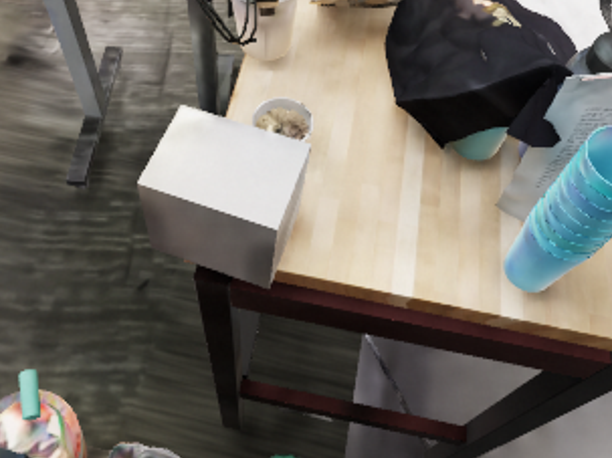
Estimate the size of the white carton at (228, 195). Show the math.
Actual size ≈ 18.9 cm
Edge pixels: (147, 166), (296, 219)
Apparent size = √((296 - 147)² + (219 - 166)²) = 158 px
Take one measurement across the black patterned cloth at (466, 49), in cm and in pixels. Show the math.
Actual size ≈ 26.5 cm
Edge pixels: (385, 51), (575, 48)
Apparent size = √((575 - 385)² + (51 - 48)²) = 190 px
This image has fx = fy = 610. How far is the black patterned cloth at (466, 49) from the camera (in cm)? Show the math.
Depth = focal length · actual size / apparent size = 610 · 26.5 / 190 = 85.1 cm
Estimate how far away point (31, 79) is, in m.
2.24
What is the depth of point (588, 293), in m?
0.75
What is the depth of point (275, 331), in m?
1.75
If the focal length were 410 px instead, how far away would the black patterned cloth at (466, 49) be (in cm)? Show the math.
Depth = focal length · actual size / apparent size = 410 · 26.5 / 190 = 57.2 cm
